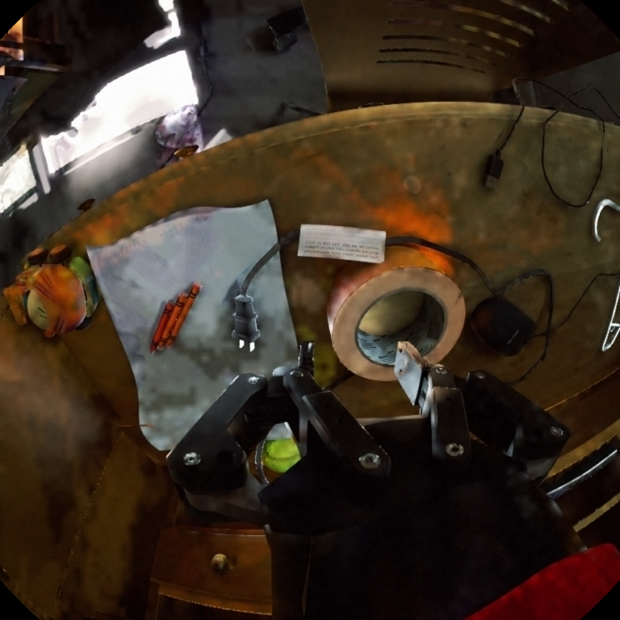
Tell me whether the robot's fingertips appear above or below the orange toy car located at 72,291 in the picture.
Below.
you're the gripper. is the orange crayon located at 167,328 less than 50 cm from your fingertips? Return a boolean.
True
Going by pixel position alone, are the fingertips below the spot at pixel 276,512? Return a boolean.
False.
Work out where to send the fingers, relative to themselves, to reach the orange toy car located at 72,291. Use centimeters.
Left 26.0 cm, up 3.0 cm, forward 6.0 cm.
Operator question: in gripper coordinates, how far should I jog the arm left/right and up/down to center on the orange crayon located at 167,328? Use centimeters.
Left 17.1 cm, down 2.1 cm.
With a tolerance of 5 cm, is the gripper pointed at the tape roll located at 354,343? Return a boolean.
True
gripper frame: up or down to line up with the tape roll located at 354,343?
Down.
